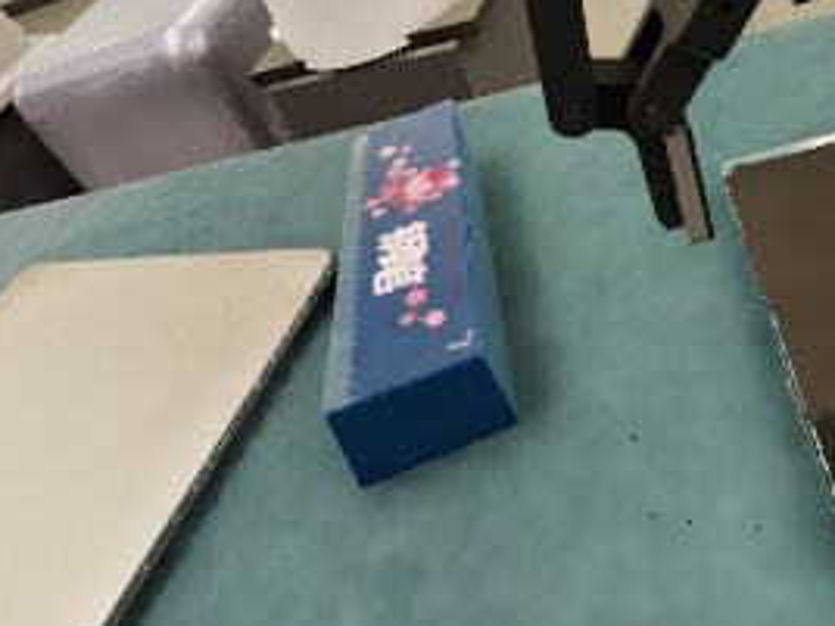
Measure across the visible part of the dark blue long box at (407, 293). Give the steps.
Physical size ≈ 5.8 cm
Edges: (333, 306), (494, 279)
Size in the image = √((494 − 333)² + (306 − 279)²) = 163 px
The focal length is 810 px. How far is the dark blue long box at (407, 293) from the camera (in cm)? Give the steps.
Distance = focal length × physical size ÷ size in the image = 810 × 5.8 ÷ 163 = 28.8 cm
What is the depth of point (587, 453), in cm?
24.5
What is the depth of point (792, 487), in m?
0.214
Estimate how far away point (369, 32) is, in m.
0.500
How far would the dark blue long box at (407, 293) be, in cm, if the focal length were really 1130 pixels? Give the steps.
Distance = focal length × physical size ÷ size in the image = 1130 × 5.8 ÷ 163 = 40.2 cm
